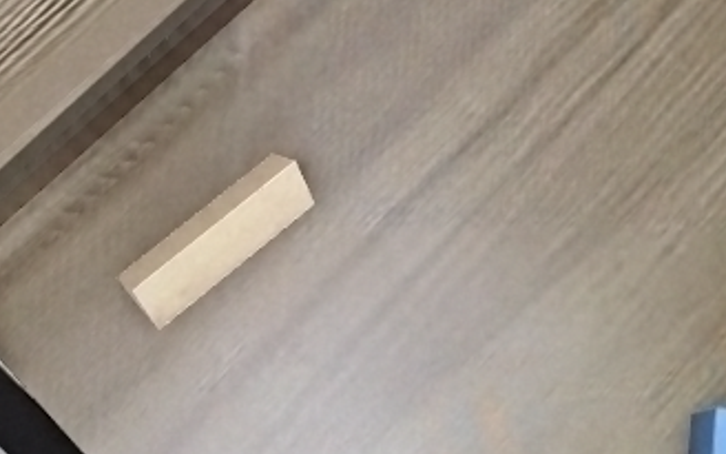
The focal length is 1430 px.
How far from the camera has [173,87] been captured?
1.817 ft

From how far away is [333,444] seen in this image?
531 millimetres

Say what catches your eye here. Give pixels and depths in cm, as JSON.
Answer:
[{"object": "natural wood triangular prism", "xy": [162, 282], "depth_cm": 52.0}]

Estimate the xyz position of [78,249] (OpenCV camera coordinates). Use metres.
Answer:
(-0.106, 0.008, 0.538)

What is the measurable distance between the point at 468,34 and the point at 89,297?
0.590 ft

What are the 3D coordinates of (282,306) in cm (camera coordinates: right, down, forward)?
(-3.0, 3.0, 54.0)

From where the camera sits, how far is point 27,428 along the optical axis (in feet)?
1.74

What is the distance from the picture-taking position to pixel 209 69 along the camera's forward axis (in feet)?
1.83

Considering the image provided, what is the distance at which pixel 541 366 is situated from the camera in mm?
544

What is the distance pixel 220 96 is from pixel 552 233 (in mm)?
140

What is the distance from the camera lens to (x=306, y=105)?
0.56 metres

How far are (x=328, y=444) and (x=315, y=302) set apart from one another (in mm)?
52

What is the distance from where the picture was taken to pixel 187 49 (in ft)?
1.83

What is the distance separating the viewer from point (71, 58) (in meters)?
0.42

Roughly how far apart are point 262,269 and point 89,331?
0.07 metres
